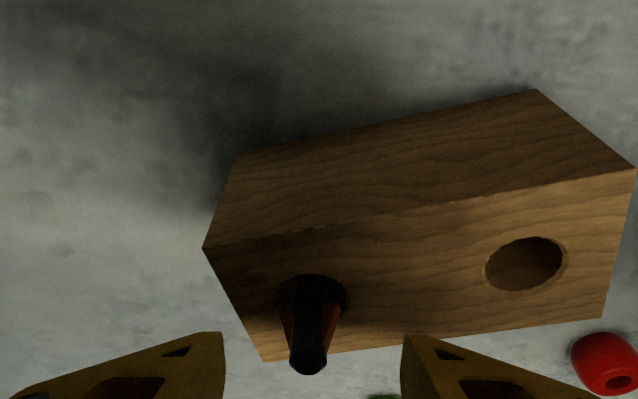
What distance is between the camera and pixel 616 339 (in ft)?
0.615

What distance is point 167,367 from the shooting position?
0.069 metres

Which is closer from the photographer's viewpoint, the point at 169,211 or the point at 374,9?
the point at 374,9

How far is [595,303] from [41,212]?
192mm

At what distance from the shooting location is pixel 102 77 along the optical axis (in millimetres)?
126

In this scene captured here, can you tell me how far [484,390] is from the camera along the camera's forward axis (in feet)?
0.226

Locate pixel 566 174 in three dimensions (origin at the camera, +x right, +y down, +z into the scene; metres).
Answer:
(0.055, -0.006, 0.089)

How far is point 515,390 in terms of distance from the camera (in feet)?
0.220

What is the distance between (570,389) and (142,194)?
0.466 ft

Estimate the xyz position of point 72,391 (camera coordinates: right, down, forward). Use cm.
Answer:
(-3.8, 2.9, 6.1)

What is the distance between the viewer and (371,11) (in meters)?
0.114

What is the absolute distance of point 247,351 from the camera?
207 millimetres

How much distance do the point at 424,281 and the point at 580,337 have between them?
145mm

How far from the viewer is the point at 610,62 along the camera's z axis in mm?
122

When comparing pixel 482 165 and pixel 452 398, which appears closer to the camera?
pixel 452 398

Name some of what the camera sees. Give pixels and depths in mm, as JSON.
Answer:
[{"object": "red bead", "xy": [595, 365], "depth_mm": 184}, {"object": "wooden block", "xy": [476, 224], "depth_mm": 94}, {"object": "pin", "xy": [310, 349], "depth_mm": 92}]

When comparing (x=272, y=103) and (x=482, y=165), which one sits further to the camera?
(x=272, y=103)

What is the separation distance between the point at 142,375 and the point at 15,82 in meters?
0.112
